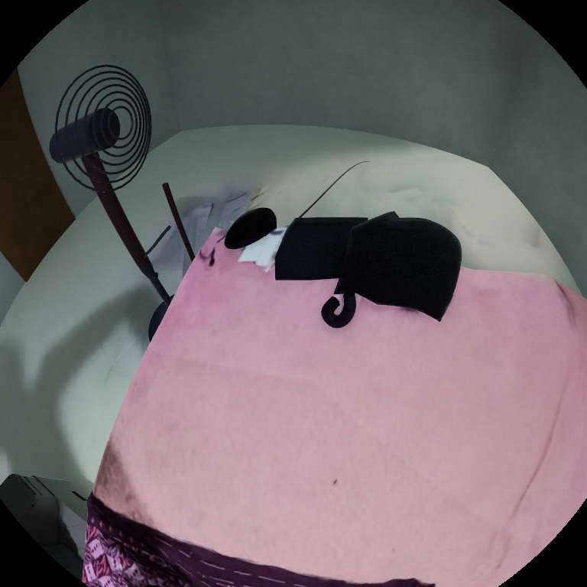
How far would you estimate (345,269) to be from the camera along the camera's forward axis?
1.837 feet

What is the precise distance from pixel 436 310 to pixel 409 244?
17.8 cm

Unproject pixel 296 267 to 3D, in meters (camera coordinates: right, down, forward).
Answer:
(0.008, -0.059, 0.550)

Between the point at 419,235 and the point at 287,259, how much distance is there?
0.348m

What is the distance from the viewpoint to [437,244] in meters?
0.593

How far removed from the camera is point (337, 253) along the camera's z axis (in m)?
0.583

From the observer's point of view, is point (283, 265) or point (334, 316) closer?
point (334, 316)

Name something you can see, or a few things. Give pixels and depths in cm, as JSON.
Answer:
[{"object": "black bag", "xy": [419, 279], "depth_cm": 52.3}, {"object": "black elongated block", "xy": [305, 248], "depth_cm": 58.6}]

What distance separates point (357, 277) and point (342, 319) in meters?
0.105

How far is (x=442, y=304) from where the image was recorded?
0.504m

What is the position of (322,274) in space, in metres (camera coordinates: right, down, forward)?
(0.064, -0.042, 0.546)

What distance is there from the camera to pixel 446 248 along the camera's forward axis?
0.611 meters

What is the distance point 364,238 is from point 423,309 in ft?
0.680

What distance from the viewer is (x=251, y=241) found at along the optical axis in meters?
0.636

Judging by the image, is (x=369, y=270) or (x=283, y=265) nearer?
(x=369, y=270)

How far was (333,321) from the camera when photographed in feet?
1.618

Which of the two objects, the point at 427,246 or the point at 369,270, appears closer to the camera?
the point at 369,270

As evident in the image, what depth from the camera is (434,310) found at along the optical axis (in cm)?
49.3
